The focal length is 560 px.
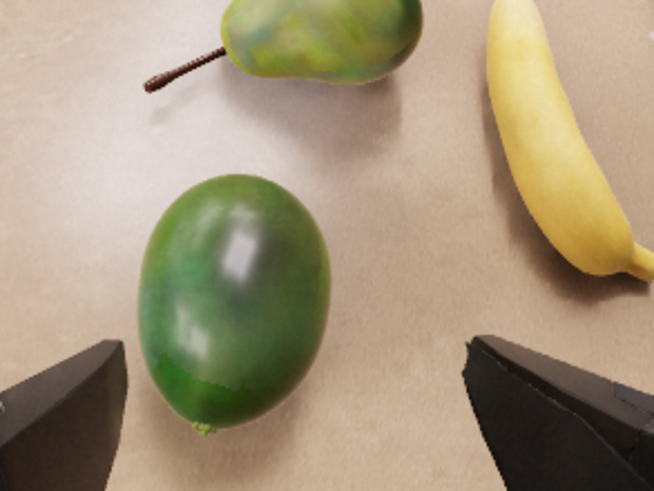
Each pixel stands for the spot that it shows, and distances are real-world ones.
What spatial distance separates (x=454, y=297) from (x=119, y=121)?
0.492 ft

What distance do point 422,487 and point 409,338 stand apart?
0.056 metres

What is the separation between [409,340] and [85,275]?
12.1 centimetres

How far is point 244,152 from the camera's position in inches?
8.55

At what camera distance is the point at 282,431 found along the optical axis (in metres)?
0.186

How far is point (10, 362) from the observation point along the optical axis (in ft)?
0.557

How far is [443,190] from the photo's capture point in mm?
233

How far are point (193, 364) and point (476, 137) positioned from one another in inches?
6.68

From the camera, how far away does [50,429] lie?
66 millimetres

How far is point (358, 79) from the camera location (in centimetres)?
21.0

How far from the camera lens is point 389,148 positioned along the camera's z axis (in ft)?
0.766

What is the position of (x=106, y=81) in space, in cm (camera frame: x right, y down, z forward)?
(-9.1, -6.9, 21.4)

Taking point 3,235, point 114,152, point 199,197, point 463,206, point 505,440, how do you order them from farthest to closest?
point 463,206 → point 114,152 → point 3,235 → point 199,197 → point 505,440

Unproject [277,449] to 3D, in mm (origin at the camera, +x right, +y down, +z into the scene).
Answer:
(-16, 70, 183)

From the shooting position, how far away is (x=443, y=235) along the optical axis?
0.226 m

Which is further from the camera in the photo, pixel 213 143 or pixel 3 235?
pixel 213 143

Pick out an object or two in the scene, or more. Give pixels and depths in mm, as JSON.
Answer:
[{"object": "green fruit", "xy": [231, 313], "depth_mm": 136}, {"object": "green pear", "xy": [340, 25], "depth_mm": 186}, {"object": "yellow banana", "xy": [530, 72], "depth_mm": 222}]

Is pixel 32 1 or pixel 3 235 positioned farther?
pixel 32 1
